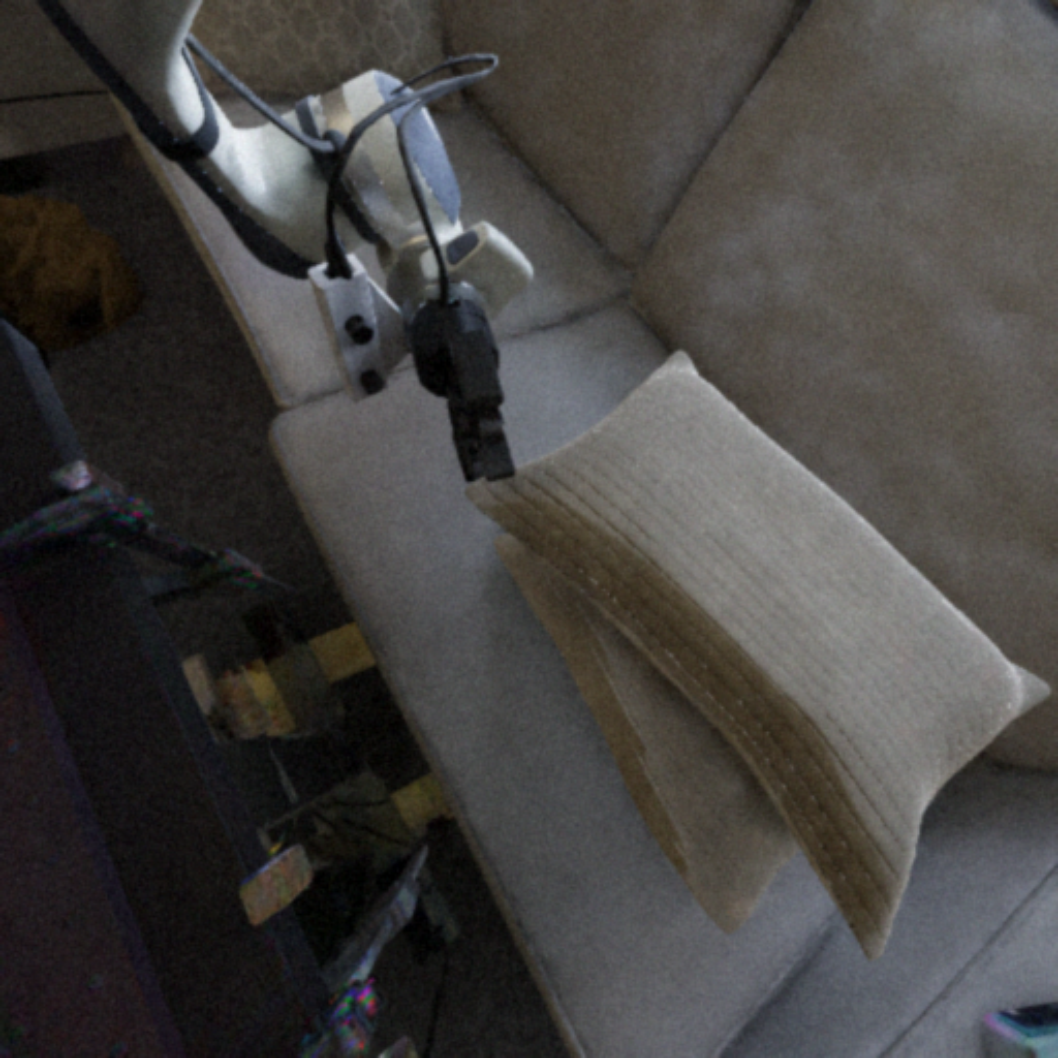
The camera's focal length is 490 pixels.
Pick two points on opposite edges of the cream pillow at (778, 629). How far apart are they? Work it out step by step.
Actual size: about 20.2 cm
Endpoints: (692, 704), (884, 538)
Size in pixels = sqrt((884 - 692)^2 + (704 - 538)^2) = 254 px
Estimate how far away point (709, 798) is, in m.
0.412
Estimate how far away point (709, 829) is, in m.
0.408
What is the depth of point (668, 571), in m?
0.338
